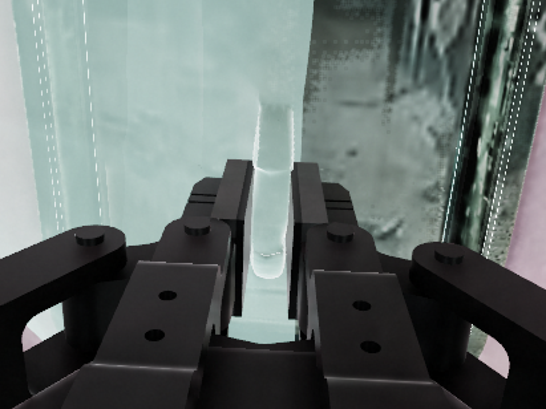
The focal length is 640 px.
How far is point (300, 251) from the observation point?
12.3 centimetres

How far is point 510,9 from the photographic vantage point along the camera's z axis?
0.738 ft

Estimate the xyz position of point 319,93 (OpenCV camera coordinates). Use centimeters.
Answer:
(1.8, -4.3, 24.9)

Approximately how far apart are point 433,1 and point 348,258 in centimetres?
15.6

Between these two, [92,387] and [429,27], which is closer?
[92,387]

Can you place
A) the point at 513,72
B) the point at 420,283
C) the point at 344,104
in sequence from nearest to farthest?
the point at 420,283 < the point at 513,72 < the point at 344,104

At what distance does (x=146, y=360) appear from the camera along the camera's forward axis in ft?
0.242

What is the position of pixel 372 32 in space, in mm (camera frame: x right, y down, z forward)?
(37, -64, 239)

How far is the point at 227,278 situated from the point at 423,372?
5.0cm

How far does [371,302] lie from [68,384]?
4.0cm

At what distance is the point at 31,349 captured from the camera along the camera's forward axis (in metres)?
0.113

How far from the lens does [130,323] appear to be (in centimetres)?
8.0

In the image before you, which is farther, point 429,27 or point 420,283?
point 429,27

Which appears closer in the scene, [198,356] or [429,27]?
[198,356]

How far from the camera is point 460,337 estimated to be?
0.111 metres

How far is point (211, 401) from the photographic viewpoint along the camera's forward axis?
77 mm

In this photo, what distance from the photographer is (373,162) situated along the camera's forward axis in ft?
0.852

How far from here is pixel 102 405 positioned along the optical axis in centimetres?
6.3

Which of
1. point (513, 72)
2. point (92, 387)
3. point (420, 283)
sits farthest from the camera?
point (513, 72)

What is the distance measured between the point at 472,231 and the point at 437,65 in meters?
0.067

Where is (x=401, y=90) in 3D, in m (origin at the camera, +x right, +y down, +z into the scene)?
(0.049, -0.043, 0.247)

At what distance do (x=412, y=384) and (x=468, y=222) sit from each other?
202 millimetres

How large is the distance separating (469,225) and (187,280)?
19.2 cm
